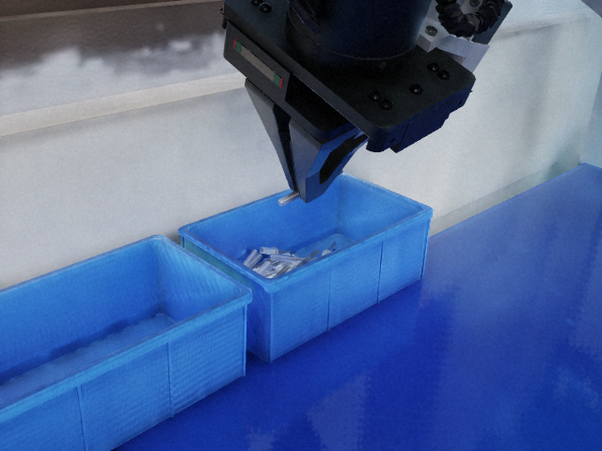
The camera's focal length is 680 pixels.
Along the camera's viewing axis, pixel column 281, row 432 is 12.9 inches out.
Pixel column 159, row 8 sits 14.6 inches from the camera.
In this image, the depth of pixel column 332, row 194 is roughly 19.0 inches.
From pixel column 203, row 396 to pixel column 93, row 53 it is 7.3 inches.
Straight-line distance, pixel column 332, row 194 to pixel column 281, row 432: 7.8 inches.
The straight-line distance between pixel column 11, row 280 and pixel column 256, row 320 is 4.9 inches.
The distance from the camera to pixel column 203, row 396 is 13.5 inches.
Pixel column 256, row 320 lies at roughly 14.4 inches from the camera.
